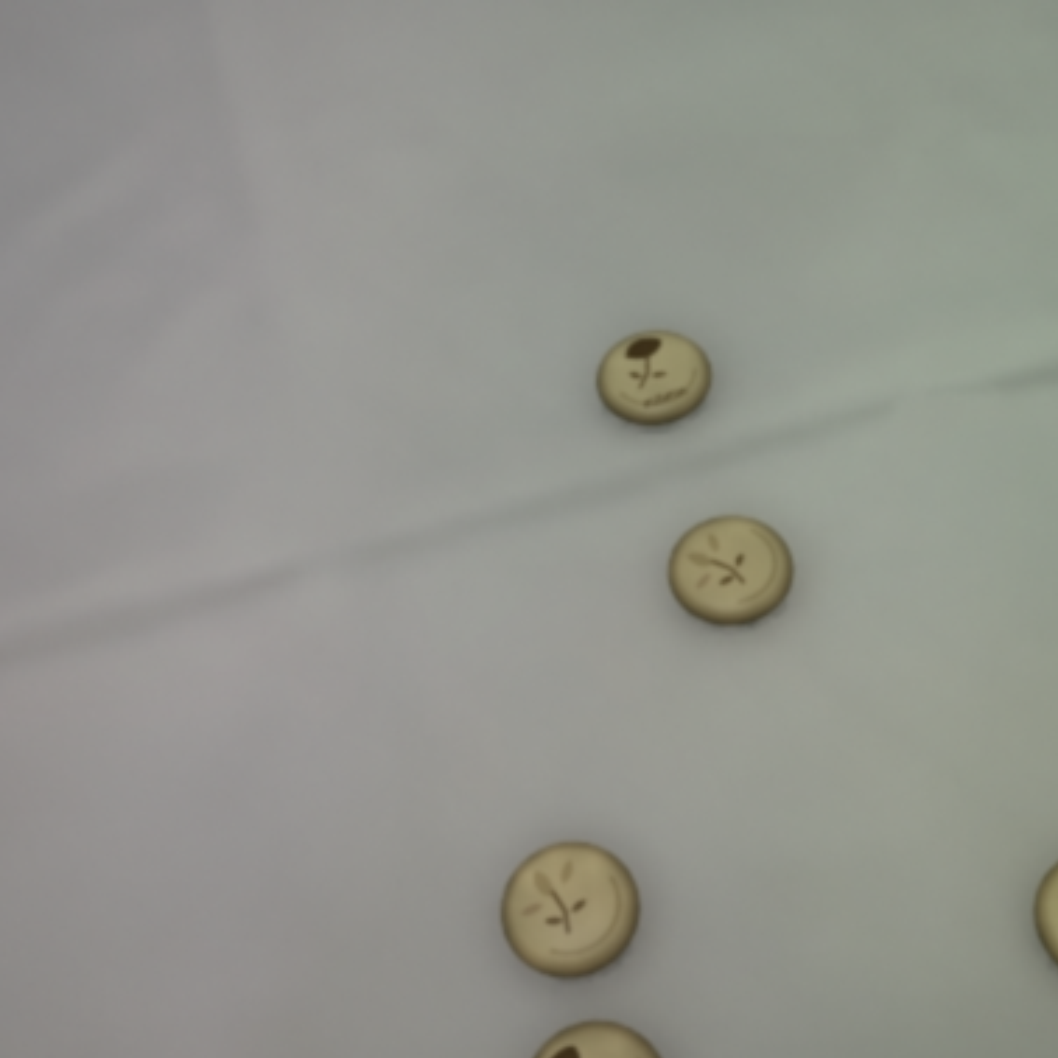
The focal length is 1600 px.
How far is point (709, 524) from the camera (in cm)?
32.4
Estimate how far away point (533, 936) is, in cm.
28.3
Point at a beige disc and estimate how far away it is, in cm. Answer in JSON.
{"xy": [650, 384], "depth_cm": 34.3}
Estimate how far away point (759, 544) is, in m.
0.320
